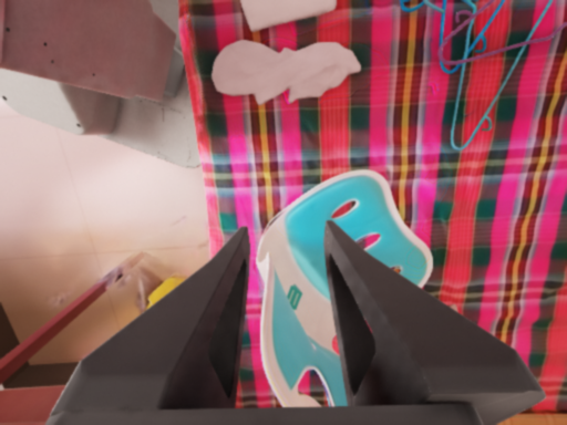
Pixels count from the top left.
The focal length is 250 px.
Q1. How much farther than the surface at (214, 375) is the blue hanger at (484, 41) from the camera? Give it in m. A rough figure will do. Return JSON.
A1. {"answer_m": 0.39}

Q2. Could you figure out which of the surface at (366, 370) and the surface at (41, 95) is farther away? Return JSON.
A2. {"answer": "surface at (41, 95)"}

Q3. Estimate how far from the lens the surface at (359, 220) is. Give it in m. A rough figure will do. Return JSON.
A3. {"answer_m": 0.55}

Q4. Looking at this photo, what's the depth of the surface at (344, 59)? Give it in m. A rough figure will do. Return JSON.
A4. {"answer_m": 0.46}

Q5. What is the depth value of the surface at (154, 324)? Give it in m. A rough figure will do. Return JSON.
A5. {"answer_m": 0.06}

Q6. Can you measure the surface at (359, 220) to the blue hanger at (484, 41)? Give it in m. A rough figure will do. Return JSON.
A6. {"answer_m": 0.39}

